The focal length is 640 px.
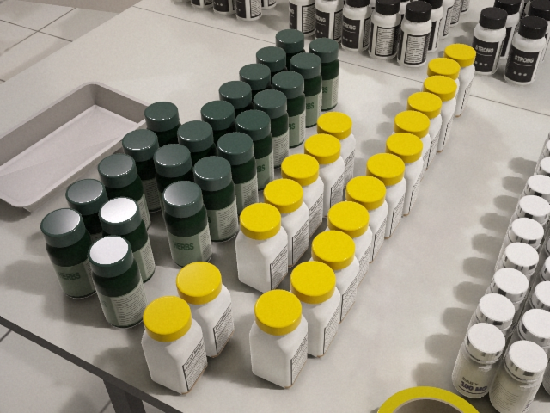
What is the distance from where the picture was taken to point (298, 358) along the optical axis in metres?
0.633

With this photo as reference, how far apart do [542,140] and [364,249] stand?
0.395 m

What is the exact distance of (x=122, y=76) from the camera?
1.080 m

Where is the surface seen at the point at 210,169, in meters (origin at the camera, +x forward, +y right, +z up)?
(0.740, -0.075, 0.043)

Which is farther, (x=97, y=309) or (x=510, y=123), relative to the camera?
(x=510, y=123)

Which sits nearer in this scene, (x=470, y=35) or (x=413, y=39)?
(x=413, y=39)

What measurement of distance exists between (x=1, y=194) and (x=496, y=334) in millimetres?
617

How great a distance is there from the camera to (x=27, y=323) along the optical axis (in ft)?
2.344

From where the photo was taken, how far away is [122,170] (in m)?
0.741

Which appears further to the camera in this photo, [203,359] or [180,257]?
[180,257]

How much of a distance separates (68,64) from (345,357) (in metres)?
0.739

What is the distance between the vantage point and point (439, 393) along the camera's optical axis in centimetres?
60.0

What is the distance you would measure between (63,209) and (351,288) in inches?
12.80

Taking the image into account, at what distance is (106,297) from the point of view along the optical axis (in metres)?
0.667

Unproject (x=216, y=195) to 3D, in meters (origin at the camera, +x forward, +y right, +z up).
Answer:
(0.744, -0.068, 0.013)

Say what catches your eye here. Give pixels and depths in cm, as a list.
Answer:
- black capped bottle [485,40]: 101.1 cm
- green bottle [77,241]: 68.4 cm

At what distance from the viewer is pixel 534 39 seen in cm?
97.5

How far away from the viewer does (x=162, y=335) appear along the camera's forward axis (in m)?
0.582
